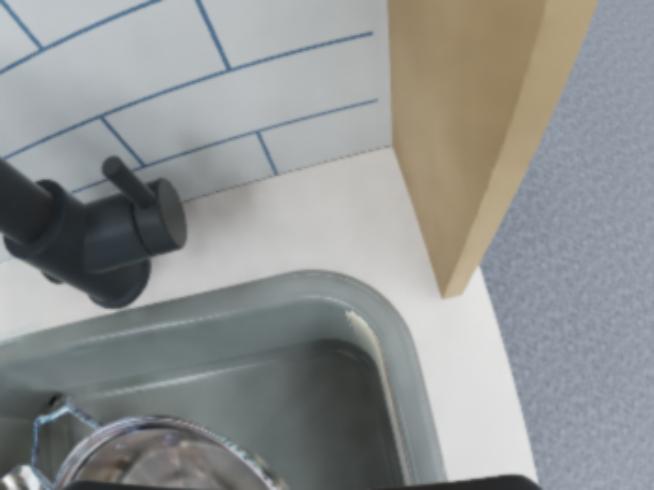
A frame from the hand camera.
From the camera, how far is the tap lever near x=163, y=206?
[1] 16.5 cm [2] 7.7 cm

[1]

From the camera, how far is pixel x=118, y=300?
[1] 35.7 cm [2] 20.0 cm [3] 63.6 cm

[2]

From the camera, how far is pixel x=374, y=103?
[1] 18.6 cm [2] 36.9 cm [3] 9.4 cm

[1]

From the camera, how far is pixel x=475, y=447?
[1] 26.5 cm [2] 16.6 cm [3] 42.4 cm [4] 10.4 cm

[2]

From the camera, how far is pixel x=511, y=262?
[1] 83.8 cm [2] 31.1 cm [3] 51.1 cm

[1]

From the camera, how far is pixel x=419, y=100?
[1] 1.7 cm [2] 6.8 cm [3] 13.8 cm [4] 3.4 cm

[3]

